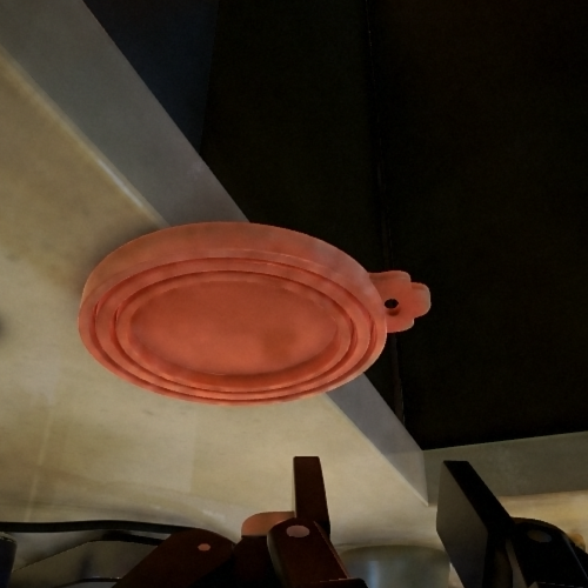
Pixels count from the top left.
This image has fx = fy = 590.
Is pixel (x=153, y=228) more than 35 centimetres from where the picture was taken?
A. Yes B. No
B. No
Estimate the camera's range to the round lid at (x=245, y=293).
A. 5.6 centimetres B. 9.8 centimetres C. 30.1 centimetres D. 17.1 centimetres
D. 17.1 centimetres
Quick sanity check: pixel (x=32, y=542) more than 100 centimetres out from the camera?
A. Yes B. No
B. No
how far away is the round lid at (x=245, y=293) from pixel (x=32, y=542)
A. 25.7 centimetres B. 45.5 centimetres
B. 45.5 centimetres
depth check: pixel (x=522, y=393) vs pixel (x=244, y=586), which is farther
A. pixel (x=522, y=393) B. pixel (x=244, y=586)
A. pixel (x=522, y=393)
